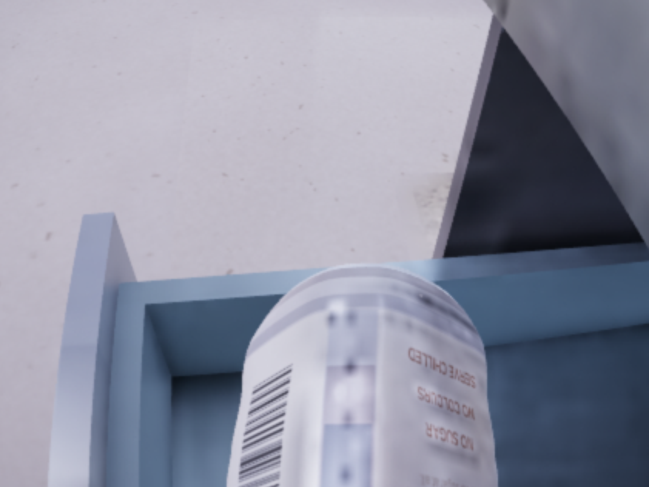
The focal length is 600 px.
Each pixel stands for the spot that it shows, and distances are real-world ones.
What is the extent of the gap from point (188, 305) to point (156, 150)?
851mm

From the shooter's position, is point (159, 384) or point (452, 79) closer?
point (159, 384)

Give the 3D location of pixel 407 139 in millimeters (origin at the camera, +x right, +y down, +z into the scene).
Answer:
(160, -202, 1150)

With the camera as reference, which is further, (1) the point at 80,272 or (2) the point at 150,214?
(2) the point at 150,214

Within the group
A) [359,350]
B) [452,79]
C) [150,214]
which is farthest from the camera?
[452,79]

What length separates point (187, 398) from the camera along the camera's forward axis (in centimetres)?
36.6

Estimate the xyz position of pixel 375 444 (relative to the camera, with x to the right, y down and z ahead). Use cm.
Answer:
(1.0, 4.3, 12.3)

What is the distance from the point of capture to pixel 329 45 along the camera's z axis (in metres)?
1.384

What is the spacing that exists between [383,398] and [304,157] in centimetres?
99.1

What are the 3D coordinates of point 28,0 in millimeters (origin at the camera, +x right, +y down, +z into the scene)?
(-906, -728, 1583)

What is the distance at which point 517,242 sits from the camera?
36.7cm

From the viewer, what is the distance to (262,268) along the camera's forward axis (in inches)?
36.40

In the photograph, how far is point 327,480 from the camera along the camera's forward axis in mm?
120

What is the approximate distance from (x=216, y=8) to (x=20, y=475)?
48.89 inches

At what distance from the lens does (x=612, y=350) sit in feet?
1.292

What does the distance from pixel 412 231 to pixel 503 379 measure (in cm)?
61.7

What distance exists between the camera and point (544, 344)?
0.398m

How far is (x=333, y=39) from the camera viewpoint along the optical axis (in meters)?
1.406

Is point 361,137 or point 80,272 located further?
point 361,137

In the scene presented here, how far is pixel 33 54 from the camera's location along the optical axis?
1.361m

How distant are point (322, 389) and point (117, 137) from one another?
1.106 meters

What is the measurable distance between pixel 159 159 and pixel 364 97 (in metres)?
0.443

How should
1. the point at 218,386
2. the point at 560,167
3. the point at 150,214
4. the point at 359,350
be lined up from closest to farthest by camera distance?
the point at 359,350 < the point at 560,167 < the point at 218,386 < the point at 150,214
